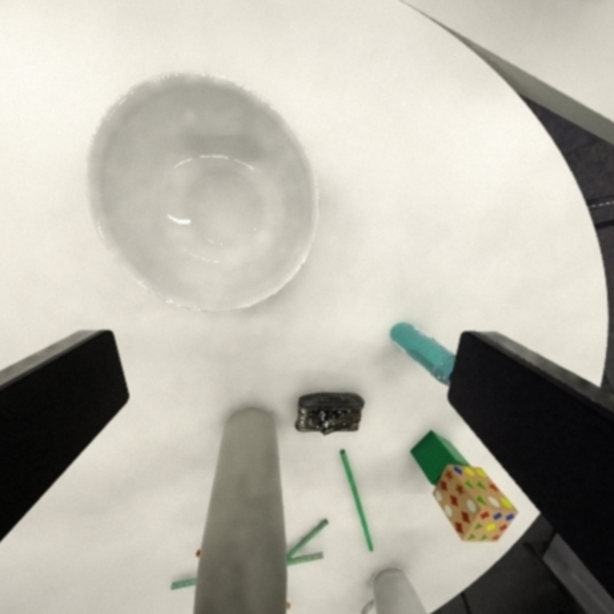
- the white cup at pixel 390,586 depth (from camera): 47.2 cm.
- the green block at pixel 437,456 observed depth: 36.5 cm.
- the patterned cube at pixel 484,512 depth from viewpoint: 29.9 cm.
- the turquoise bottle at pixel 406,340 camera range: 28.3 cm.
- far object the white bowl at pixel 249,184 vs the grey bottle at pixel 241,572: The white bowl.
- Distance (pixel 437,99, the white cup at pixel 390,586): 74.8 cm.
